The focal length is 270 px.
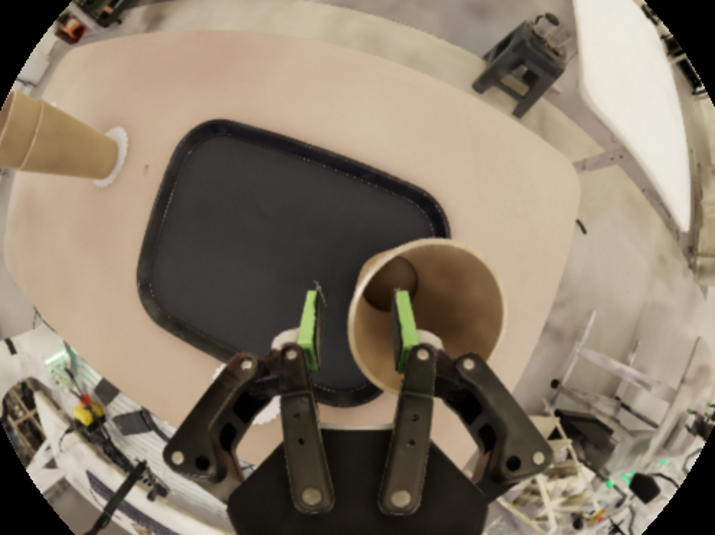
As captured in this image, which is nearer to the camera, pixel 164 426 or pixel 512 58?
pixel 164 426

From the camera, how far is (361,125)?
0.912 feet

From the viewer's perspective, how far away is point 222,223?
0.913 feet

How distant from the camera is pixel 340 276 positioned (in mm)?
288

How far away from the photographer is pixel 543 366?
4.223 ft

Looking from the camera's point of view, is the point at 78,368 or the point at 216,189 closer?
the point at 216,189

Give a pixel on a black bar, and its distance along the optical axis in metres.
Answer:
[121, 420], 0.429 metres

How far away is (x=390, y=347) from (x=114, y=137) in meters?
0.483

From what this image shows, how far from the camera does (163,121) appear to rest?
0.265 m

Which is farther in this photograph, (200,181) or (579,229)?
(579,229)

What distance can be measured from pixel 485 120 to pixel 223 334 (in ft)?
1.383

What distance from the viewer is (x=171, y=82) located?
10.20 inches

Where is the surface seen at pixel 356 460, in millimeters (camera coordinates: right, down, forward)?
(0, 61, 69)

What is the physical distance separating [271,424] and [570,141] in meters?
1.959

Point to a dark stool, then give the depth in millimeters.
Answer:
[541, 76], 806 millimeters

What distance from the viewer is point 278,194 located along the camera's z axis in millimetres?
278

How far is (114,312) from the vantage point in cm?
28.4

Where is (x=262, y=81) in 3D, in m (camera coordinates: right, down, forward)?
(-0.120, -0.234, 0.267)

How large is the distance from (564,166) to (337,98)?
0.330 m

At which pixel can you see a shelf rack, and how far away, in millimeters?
(547, 423), 1086 millimeters
